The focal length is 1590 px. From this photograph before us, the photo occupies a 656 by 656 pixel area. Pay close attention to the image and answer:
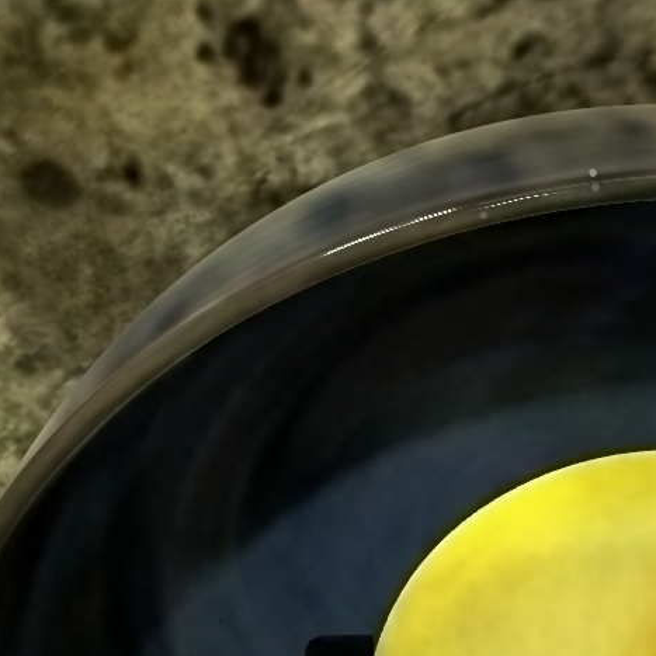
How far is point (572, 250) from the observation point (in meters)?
0.226

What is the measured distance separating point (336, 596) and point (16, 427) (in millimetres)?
59

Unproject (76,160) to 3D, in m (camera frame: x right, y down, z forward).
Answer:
(-0.036, -0.024, 0.233)

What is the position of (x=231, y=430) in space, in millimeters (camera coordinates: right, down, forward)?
(-15, 16, 243)

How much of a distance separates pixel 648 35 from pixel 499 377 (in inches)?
2.08

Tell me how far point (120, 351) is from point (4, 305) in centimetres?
6.9

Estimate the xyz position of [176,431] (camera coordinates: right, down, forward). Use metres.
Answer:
(-0.023, 0.016, 0.238)

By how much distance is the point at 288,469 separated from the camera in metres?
0.248

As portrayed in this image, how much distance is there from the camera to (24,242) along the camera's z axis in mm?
240

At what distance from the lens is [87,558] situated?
239 mm

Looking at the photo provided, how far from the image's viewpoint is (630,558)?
0.421 feet

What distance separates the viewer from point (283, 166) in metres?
0.232

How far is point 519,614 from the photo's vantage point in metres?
0.128

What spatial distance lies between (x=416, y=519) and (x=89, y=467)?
0.185 ft

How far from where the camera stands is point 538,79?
0.224 m

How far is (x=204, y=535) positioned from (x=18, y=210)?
0.194 feet

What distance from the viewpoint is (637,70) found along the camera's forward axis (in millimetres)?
223
